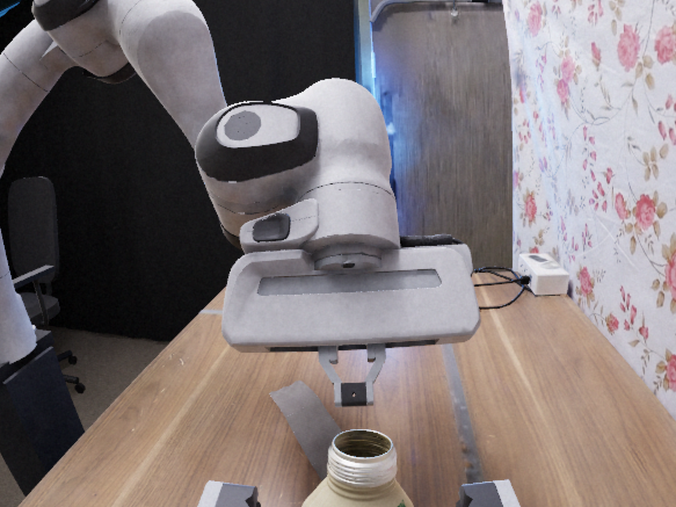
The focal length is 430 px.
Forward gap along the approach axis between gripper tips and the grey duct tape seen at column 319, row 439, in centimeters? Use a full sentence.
The remaining forward travel before the fingers are even with the grey duct tape seen at column 319, row 439 is 28.6 centimeters.
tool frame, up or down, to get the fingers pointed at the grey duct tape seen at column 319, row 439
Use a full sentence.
For pointing at the grey duct tape seen at column 319, row 439, the required vertical shift in the tool frame is down.
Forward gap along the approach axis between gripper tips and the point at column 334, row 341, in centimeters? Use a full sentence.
The remaining forward travel before the fingers are even with the point at column 334, row 341 is 19.4 centimeters.
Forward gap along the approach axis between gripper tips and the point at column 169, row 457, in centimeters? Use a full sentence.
The remaining forward travel before the fingers are even with the point at column 169, row 457 is 25.2 centimeters.
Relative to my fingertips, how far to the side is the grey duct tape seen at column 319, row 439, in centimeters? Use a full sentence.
The side offset from the fingertips to the grey duct tape seen at column 319, row 439 works out to 3.9 centimeters to the left.
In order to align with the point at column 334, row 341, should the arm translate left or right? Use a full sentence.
The lateral correction needed for the point at column 334, row 341 is to the left.
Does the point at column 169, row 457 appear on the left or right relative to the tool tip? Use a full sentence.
To line up with the point at column 169, row 457, the gripper must shift left.
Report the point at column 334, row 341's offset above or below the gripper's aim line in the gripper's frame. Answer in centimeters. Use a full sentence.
The up/down offset of the point at column 334, row 341 from the tool axis, in the gripper's frame, is 4.7 centimeters down.
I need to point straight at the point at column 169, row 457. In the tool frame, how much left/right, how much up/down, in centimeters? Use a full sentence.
The alignment correction needed for the point at column 169, row 457 in the gripper's frame is 20.8 centimeters to the left and 23.9 centimeters down.
